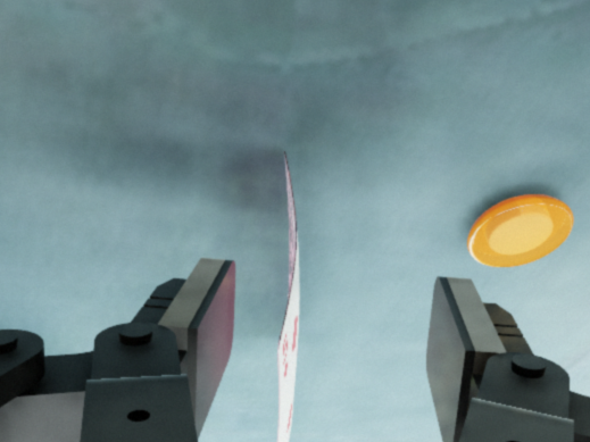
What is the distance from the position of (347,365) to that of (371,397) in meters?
0.030

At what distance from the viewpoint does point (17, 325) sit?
22.2 cm

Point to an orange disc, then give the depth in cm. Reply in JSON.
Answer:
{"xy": [533, 234], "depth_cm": 20.4}

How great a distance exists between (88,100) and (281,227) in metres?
0.064

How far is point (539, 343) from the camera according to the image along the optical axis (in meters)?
0.272

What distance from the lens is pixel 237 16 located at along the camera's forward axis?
14.8cm

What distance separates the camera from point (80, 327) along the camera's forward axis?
0.227 metres

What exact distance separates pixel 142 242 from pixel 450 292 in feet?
0.302

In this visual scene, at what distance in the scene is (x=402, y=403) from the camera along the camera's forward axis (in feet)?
0.976

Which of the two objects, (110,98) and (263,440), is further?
(263,440)

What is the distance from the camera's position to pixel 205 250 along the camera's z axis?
205mm

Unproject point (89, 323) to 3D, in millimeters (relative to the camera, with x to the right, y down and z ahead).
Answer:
(-62, 31, 226)

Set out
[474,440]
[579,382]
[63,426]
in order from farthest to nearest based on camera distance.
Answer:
[579,382] > [63,426] > [474,440]

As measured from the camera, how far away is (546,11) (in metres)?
0.156

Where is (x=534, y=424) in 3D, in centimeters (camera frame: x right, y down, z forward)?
(2.8, 2.4, 8.6)

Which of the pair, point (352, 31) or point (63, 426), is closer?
point (63, 426)

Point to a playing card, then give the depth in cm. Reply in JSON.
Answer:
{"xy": [285, 356], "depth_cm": 15.5}

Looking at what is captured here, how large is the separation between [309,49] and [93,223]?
7.4 cm

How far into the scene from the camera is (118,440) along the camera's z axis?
0.078 metres
